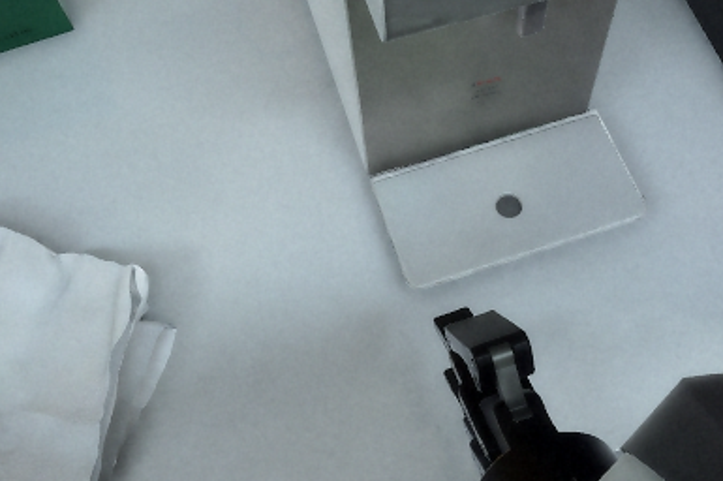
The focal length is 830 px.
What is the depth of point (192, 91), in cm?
68.7
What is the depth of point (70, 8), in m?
0.732
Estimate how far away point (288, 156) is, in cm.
65.5
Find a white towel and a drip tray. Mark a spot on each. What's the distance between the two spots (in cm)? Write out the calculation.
White towel: at (42, 367), depth ~ 57.5 cm
Drip tray: at (474, 207), depth ~ 60.1 cm
Gap across the image ~ 32.0 cm
Depth gap = 60.1 - 57.5 = 2.6 cm
Total distance = sqrt(gap across the image**2 + depth gap**2) = sqrt(32.0**2 + 2.6**2) = 32.1 cm
